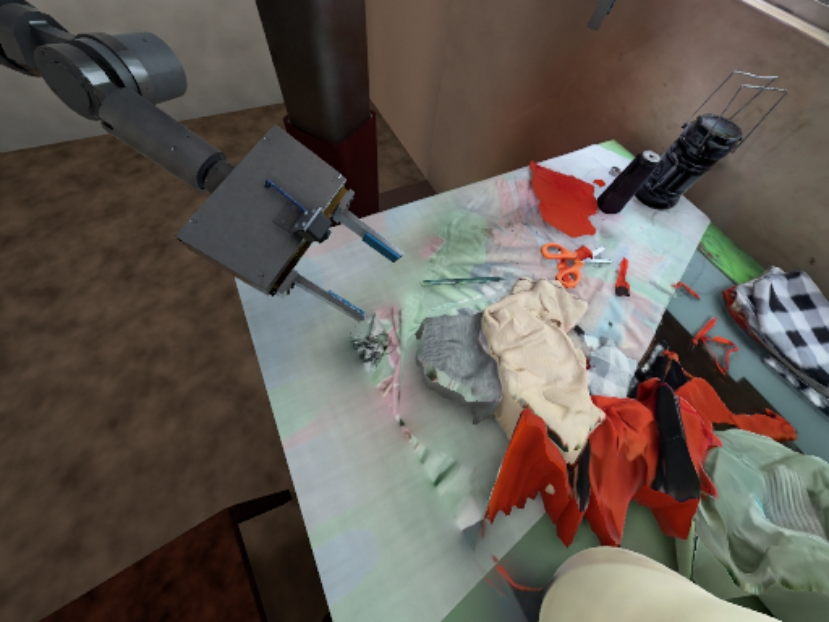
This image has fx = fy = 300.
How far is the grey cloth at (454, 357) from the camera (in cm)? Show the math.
Physical span ≈ 15.5 cm
Endpoints: (442, 314), (475, 424)
Span in the image = √((475 - 442)² + (424 - 314)²) = 115 px
Distance = focal length · physical span / span in the image = 300 · 15.5 / 115 = 40.4 cm
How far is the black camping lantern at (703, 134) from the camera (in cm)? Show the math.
Physical span ≈ 9.0 cm
Endpoints: (687, 119), (725, 155)
Span in the image = √((725 - 687)² + (155 - 119)²) = 52 px
Distance = focal length · physical span / span in the image = 300 · 9.0 / 52 = 51.9 cm
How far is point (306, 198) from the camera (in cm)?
29.9
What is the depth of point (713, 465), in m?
0.36
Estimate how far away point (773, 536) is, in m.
0.31
